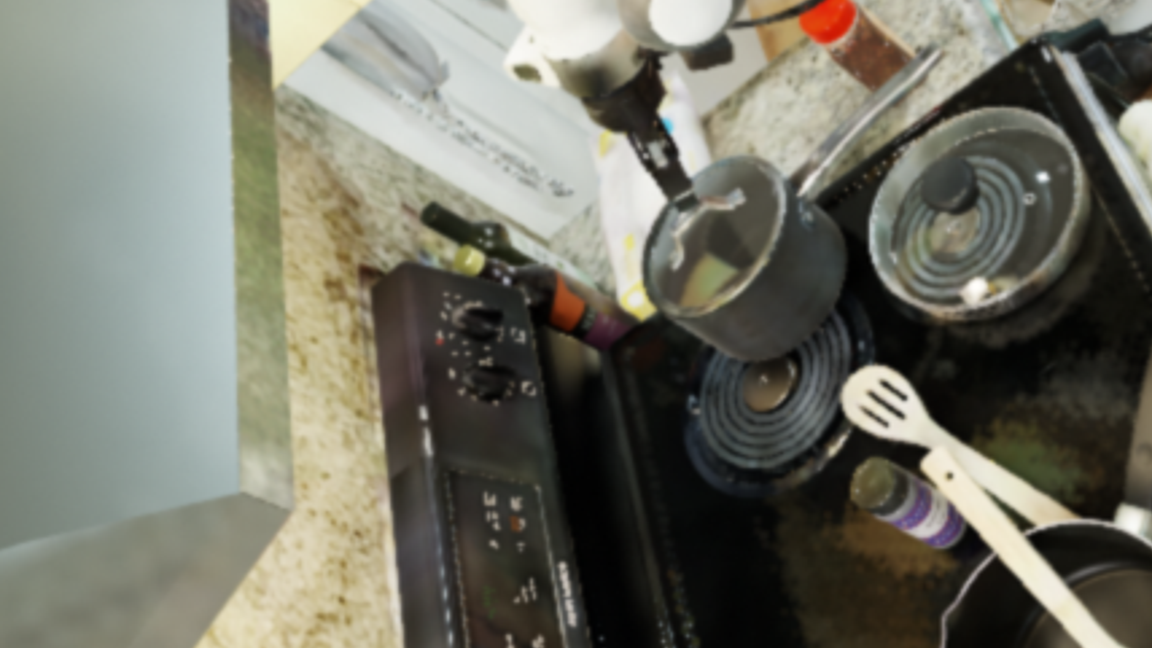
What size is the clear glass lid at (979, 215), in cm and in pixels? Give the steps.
Real size ≈ 20.3 cm
Opposite edges: (899, 296), (1062, 133)
Apparent size = √((1062 - 899)² + (296 - 133)²) = 231 px
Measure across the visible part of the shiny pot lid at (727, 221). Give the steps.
Real size ≈ 17.5 cm
Opposite edges: (651, 298), (777, 172)
Apparent size = √((777 - 651)² + (298 - 172)²) = 178 px
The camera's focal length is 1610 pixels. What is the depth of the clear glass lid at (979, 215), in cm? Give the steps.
Depth = focal length · real size / apparent size = 1610 · 20.3 / 231 = 141.5 cm
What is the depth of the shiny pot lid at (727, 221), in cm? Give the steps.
Depth = focal length · real size / apparent size = 1610 · 17.5 / 178 = 158.3 cm
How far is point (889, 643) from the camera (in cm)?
137.3
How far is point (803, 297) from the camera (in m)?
1.527
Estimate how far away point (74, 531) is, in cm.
69.6
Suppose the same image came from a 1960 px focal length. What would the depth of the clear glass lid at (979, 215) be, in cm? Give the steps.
Depth = focal length · real size / apparent size = 1960 · 20.3 / 231 = 172.2 cm
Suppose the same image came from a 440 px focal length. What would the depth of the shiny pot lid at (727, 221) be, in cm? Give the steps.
Depth = focal length · real size / apparent size = 440 · 17.5 / 178 = 43.3 cm
